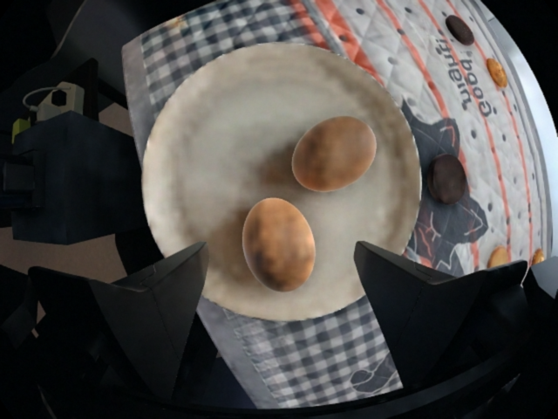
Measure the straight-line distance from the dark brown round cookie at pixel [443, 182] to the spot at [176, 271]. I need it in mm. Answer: 201 mm
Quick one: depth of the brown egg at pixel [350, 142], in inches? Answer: 4.7 in
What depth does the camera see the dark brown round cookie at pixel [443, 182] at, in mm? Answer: 162 mm
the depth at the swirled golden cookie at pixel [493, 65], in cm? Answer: 16.1 cm
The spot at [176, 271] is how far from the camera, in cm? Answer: 7.3 cm
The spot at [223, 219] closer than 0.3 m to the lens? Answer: Yes
